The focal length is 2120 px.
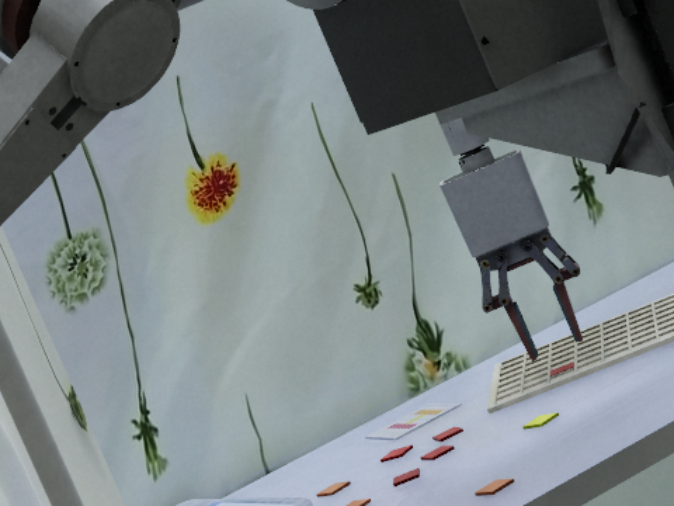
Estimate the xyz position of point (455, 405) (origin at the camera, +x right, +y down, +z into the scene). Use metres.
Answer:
(0.124, 0.159, 2.211)

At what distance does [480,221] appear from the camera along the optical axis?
2.12 m

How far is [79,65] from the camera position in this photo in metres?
1.27

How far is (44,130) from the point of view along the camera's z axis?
1283 millimetres

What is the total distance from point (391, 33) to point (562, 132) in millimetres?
139

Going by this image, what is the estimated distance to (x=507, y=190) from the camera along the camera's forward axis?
211.1cm

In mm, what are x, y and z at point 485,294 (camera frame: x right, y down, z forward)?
(149, 42, 2136)

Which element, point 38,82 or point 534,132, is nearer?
point 38,82

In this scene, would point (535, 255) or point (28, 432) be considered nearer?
point (28, 432)

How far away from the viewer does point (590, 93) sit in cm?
145.1

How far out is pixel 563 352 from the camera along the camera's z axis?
224.6cm

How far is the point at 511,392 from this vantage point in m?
2.14

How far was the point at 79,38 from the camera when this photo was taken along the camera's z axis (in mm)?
1258

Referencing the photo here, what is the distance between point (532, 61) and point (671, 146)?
114 millimetres

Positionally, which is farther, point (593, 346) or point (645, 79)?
point (593, 346)

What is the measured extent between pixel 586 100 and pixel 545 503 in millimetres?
412

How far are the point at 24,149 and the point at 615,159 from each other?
1.348 feet
